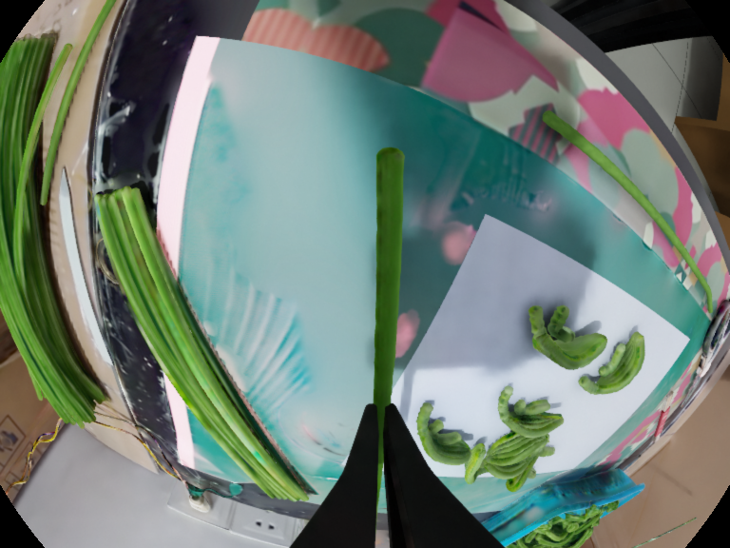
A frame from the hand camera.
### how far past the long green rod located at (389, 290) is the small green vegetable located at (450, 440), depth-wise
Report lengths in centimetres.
Looks like 10 cm.

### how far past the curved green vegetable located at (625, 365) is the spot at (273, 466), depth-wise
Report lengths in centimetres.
Looks like 5 cm.

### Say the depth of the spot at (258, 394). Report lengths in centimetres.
It's 16 cm away.

